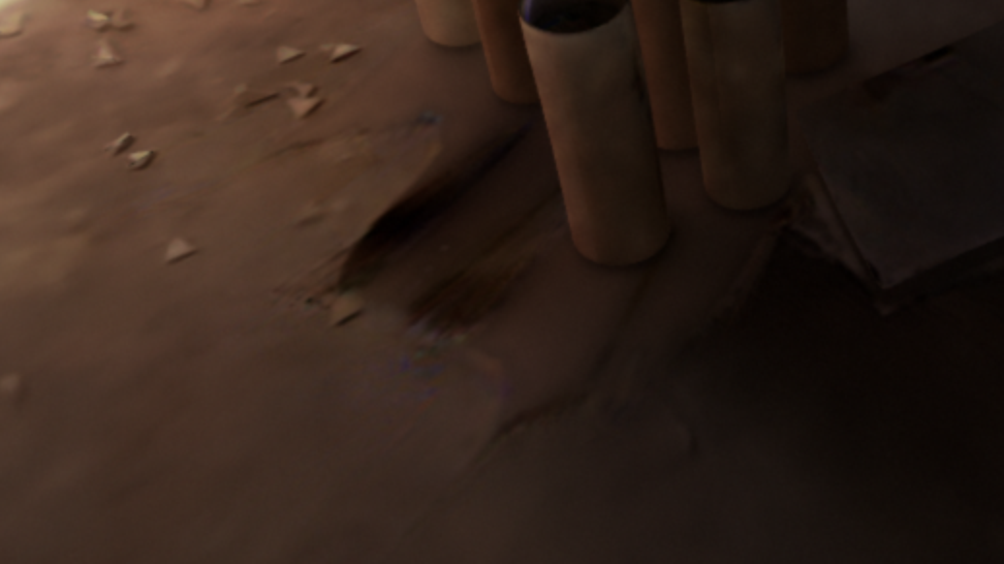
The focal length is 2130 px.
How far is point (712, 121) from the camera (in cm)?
269.5
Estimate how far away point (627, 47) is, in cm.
253.8
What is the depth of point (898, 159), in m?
2.764
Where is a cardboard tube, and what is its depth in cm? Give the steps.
Position in the image: (737, 86)
Endpoints: (690, 84), (784, 72)
Span in pixels = √((784 - 690)² + (84 - 72)²) = 95 px
True span ≈ 11.7 cm
Distance from the camera = focal length · true span / span in pixels = 2130 · 11.7 / 95 = 262.3 cm
